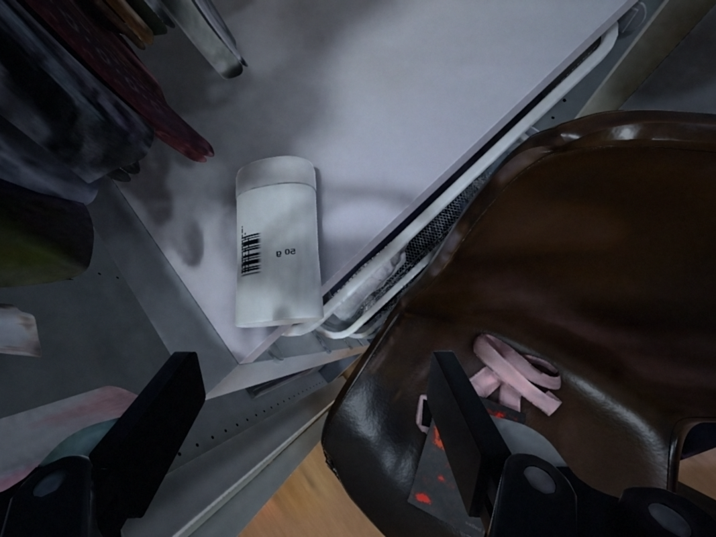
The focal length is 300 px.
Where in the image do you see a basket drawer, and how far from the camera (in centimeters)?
(578,73), 28.5 centimeters

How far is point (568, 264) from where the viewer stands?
36.8 cm

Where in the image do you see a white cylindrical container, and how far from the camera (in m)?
(286, 224), 0.188 m

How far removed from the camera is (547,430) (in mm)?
539

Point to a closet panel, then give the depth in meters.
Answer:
[222, 527], 0.339 meters

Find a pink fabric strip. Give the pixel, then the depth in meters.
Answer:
[500,364], 0.553 meters

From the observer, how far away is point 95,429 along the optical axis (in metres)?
0.07

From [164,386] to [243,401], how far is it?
0.52 m

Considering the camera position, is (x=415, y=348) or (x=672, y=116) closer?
(x=672, y=116)

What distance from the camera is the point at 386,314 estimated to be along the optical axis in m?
0.64

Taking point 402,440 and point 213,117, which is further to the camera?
point 402,440

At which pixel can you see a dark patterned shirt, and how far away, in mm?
(78, 127), 97 mm

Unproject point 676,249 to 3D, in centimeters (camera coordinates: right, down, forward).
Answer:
(30.8, -1.8, 31.1)

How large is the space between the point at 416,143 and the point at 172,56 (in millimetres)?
267

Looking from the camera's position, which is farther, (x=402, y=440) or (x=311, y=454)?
(x=311, y=454)

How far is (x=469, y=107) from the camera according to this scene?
8.74 inches

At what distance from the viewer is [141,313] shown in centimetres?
47.2

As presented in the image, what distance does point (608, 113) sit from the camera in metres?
0.25

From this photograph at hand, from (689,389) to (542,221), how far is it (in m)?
0.33

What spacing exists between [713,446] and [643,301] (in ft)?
2.49

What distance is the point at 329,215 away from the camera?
21.9cm

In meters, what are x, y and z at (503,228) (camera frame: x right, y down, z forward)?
(0.164, -0.045, 0.350)
